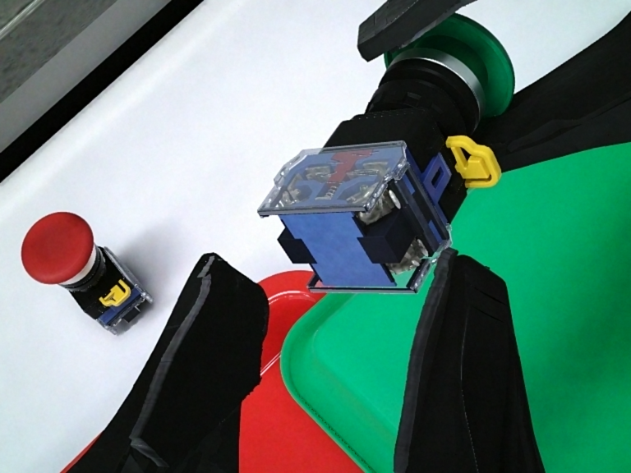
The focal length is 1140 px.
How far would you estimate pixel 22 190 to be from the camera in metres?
0.66

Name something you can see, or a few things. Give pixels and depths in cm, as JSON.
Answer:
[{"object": "green button", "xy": [389, 164], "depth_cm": 25.7}, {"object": "red button", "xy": [108, 290], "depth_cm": 57.2}]

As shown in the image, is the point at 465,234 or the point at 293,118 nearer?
the point at 465,234

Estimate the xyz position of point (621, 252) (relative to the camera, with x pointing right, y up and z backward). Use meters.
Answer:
(0.134, -0.007, -0.499)

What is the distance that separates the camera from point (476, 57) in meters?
0.30

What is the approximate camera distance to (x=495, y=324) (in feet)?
0.78

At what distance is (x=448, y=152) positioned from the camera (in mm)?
276

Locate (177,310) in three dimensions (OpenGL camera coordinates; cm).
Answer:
(-3.3, -1.8, -27.5)

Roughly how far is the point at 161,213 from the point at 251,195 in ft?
0.17

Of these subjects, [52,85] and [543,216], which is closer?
[543,216]

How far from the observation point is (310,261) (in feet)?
0.90

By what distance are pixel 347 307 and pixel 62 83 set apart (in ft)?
0.82

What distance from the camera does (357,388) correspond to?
491mm

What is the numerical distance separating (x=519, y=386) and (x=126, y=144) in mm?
446

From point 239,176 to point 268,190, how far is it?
0.02m

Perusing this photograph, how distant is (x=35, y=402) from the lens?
23.65 inches

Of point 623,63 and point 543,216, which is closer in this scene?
point 623,63

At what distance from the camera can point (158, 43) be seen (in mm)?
674
